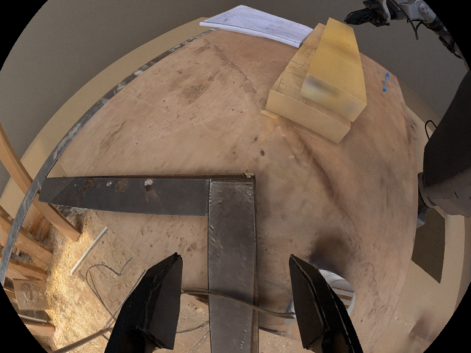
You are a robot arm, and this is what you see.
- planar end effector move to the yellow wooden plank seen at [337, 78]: Right 11 cm; up 12 cm
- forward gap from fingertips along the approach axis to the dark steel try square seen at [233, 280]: 1 cm
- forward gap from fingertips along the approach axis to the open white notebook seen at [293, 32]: 32 cm
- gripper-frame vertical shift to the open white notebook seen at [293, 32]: Up 27 cm
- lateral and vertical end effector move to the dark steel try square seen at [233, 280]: Left 0 cm; down 3 cm
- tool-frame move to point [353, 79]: Right 13 cm; up 13 cm; forward 11 cm
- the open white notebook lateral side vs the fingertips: Right
